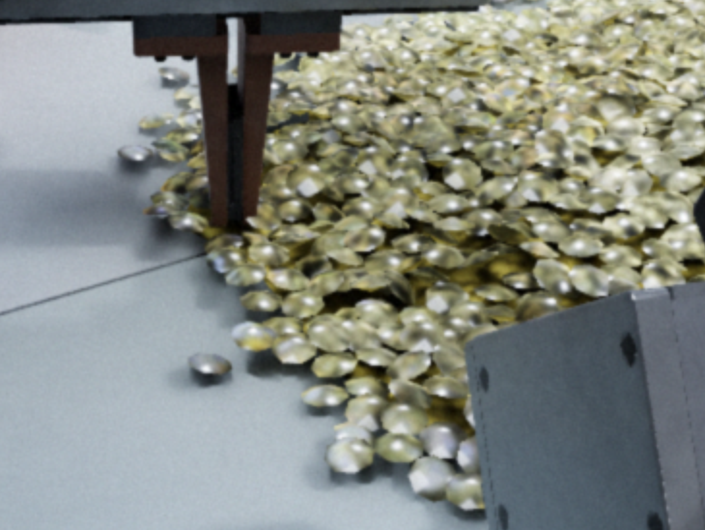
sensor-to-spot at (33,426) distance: 41 centimeters
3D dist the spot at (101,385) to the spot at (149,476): 4 centimeters
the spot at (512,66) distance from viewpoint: 57 centimeters
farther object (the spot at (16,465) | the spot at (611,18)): the spot at (611,18)
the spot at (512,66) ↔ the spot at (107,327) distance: 20 centimeters
